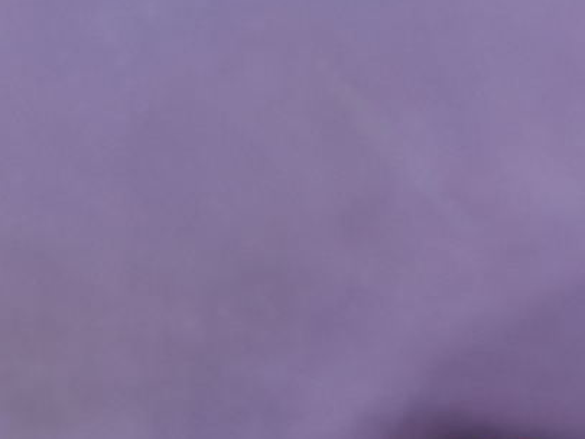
direct distance the spot at (351, 165)–the spot at (475, 20) (mm): 22
the spot at (351, 165) depth value (mm): 177
estimated 3D distance, the spot at (552, 33) to the spot at (233, 267) (mm): 47
the spot at (101, 322) distance from viewpoint (mm): 180
the spot at (223, 283) camera distance (mm): 179
real distance the spot at (224, 227) to the spot at (101, 322) (mm): 19
the spot at (224, 227) distance to camera (mm): 178
